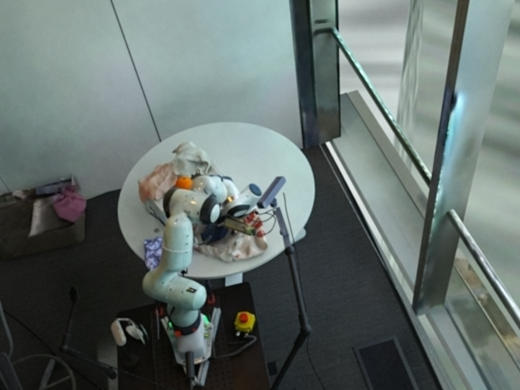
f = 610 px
Query: Planning a pinch grasp on the light grey cloth at 191,156: how wide is it?
Result: 0.18 meters.
Query: For this image, determine the depth of the pink cloth at 163,180.
Result: 2.91 meters.
Query: What is the distance between the camera and the stop switch at 244,318?
Result: 2.53 meters.
